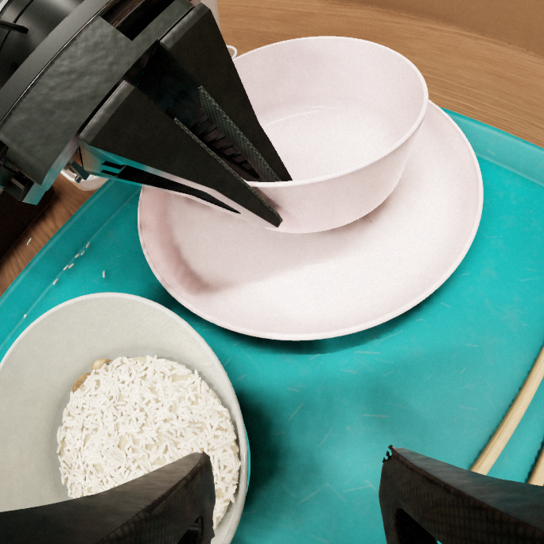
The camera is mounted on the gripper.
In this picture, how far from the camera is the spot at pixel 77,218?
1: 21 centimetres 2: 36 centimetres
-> 1
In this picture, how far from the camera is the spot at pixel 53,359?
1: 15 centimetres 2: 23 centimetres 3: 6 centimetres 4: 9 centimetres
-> 1
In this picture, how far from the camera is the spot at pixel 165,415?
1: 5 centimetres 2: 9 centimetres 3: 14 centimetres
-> 3
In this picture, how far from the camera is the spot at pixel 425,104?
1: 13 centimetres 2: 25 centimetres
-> 1
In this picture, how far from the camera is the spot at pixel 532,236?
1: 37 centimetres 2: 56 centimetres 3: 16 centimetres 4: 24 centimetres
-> 3
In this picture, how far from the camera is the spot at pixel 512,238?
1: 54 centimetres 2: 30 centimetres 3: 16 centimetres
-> 3
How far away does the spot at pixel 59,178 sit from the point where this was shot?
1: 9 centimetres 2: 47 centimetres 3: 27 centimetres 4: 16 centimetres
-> 3
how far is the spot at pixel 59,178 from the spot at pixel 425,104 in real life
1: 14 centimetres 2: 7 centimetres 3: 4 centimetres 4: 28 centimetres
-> 4
